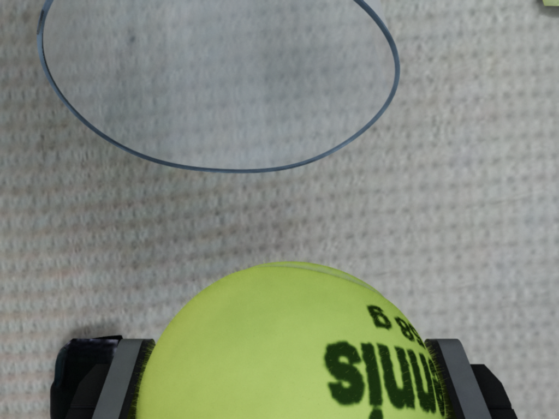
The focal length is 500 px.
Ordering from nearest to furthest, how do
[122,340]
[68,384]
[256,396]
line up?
[256,396], [122,340], [68,384]

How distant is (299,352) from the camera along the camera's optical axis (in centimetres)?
8.5

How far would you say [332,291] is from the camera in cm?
9.6

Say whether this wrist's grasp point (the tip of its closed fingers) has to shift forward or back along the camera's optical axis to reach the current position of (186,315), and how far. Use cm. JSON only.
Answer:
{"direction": "back", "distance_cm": 1.8}

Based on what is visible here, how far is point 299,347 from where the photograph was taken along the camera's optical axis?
85 mm

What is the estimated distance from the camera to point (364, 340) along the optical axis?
0.09m

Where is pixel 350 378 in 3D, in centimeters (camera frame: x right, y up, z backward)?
(1.2, -2.8, -8.3)

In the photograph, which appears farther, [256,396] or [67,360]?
[67,360]

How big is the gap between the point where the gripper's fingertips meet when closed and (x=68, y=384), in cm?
18.8

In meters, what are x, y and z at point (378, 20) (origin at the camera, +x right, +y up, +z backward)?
(0.020, 0.037, -0.100)

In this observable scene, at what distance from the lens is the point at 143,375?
0.335 ft

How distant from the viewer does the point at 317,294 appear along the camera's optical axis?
0.10 m

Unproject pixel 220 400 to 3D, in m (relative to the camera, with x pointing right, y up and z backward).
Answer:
(-0.010, -0.031, -0.083)

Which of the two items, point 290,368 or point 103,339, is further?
point 103,339

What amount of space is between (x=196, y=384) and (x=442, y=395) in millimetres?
50

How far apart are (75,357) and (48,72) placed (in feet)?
0.64

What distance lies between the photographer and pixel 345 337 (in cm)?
8.8

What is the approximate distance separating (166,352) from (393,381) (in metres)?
0.04

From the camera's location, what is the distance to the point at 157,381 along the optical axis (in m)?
0.09

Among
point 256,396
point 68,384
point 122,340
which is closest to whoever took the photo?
point 256,396

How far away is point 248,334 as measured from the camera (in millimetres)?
88

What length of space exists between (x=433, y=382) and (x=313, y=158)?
0.07 metres

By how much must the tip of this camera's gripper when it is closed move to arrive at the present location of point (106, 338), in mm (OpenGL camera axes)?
(-96, -33, -156)

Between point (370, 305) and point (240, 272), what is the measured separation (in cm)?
2.8

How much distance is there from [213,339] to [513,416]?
6.2 centimetres

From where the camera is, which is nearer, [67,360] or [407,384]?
[407,384]

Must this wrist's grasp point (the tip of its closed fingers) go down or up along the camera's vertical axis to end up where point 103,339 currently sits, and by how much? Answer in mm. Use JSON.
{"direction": "down", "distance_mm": 31}
